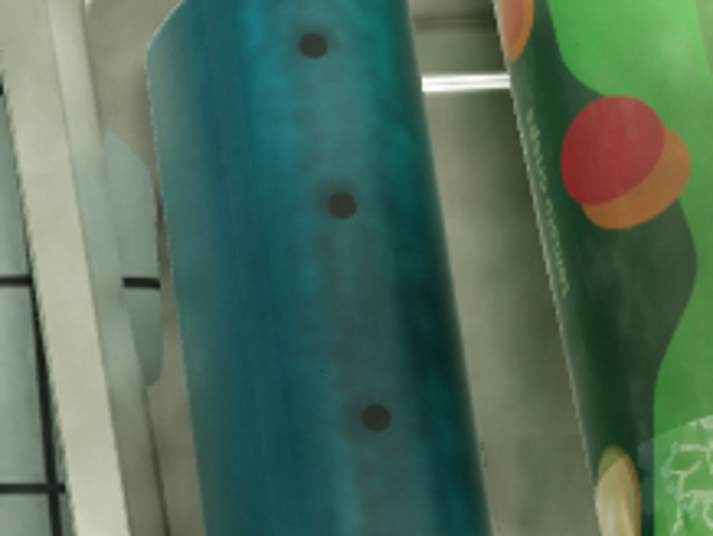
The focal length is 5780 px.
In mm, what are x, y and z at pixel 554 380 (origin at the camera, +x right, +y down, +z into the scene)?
(42, 24, 1227)

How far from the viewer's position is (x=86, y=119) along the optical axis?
1228 millimetres

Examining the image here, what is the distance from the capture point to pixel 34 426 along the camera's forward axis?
119.8 cm

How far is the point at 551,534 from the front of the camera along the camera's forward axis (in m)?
1.210

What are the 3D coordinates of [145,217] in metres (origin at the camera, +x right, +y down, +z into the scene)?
(-0.045, -0.011, 1.226)

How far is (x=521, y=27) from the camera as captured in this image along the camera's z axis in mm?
1219

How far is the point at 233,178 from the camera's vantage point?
47.09 inches

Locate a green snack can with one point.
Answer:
(616, 57)

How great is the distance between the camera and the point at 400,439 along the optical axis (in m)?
1.164

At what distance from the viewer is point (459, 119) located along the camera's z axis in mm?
1253

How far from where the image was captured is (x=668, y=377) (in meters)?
1.167

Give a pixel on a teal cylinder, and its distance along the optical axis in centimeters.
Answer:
(292, 357), 117.3 centimeters

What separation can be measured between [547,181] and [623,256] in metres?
0.032
